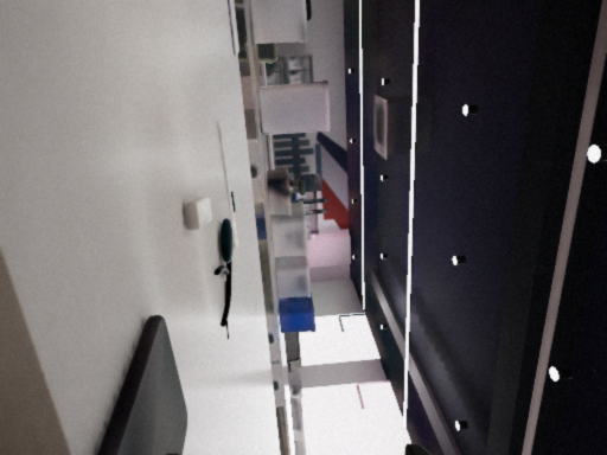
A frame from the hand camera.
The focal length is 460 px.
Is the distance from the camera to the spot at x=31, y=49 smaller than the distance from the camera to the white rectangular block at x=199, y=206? Yes
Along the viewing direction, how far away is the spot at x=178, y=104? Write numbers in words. Four hundred fifteen millimetres
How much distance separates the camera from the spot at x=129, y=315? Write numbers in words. Two hundred forty-six millimetres
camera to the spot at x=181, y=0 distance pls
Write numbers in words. Four hundred seventy-five millimetres
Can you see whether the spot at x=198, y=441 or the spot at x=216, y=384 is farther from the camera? The spot at x=216, y=384
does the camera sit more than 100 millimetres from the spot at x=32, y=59 Yes
